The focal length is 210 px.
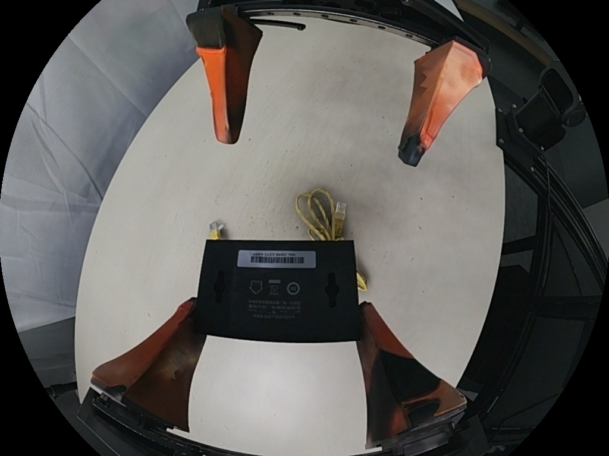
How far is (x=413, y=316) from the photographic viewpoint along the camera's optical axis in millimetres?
211

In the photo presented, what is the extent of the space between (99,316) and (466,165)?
69.6 cm

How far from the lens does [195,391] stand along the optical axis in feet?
0.678

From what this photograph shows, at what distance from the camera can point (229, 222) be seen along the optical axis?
0.254m

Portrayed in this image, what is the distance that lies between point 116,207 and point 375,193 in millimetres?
438

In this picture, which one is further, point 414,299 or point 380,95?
point 380,95

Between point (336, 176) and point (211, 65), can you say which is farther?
point (336, 176)

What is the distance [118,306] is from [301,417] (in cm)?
33.4

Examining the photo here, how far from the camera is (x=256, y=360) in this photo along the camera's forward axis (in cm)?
21.5

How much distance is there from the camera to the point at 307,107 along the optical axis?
11.20 inches

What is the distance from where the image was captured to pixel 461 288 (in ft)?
0.692

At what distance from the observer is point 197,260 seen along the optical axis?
0.247 m

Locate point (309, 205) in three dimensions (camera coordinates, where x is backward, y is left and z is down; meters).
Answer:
(-0.223, -0.005, -0.024)

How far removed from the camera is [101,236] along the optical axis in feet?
0.897

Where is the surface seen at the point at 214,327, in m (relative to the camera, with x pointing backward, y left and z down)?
(-0.089, 0.044, 0.049)

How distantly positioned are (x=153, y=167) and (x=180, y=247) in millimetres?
166

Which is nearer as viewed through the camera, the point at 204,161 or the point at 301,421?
the point at 301,421
